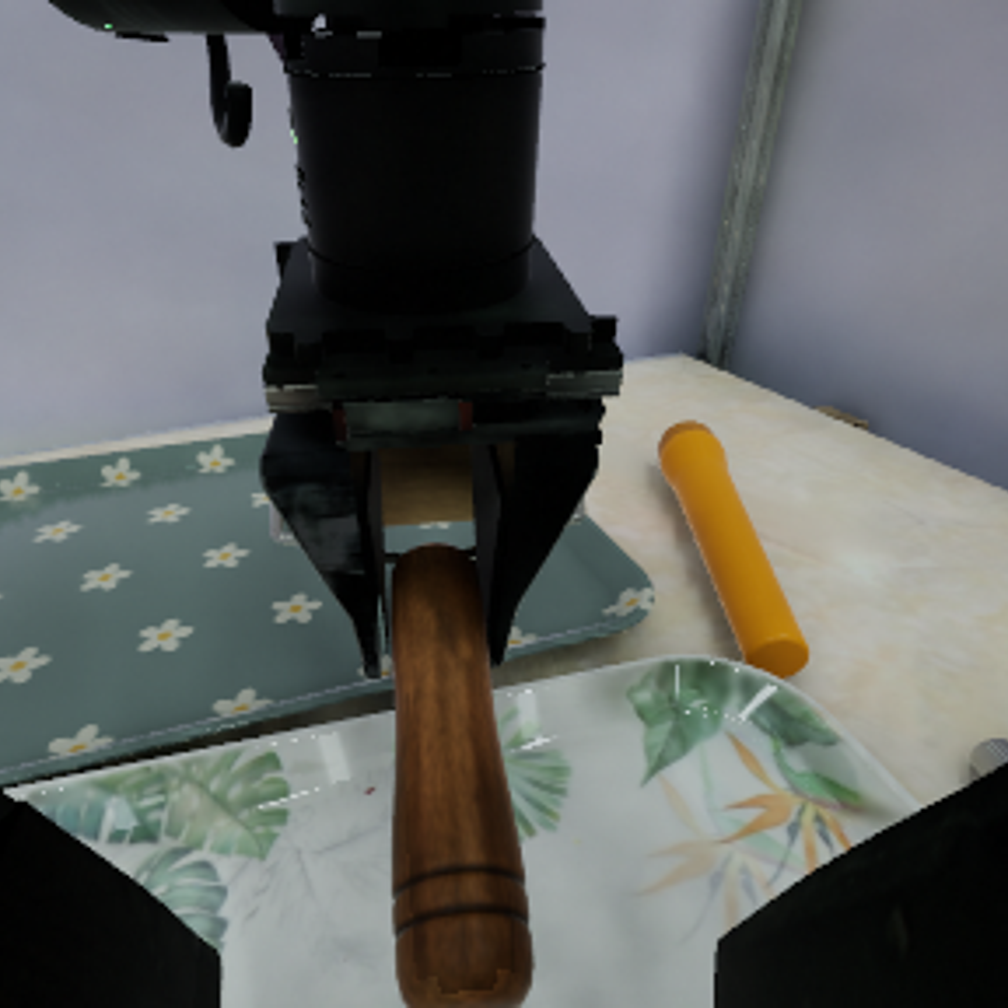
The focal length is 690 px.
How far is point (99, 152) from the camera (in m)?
0.517
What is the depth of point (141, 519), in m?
0.465
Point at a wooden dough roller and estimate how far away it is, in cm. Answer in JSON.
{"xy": [446, 652], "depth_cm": 17.4}
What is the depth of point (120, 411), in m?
0.607
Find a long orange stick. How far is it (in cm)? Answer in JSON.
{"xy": [708, 516], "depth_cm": 41.7}
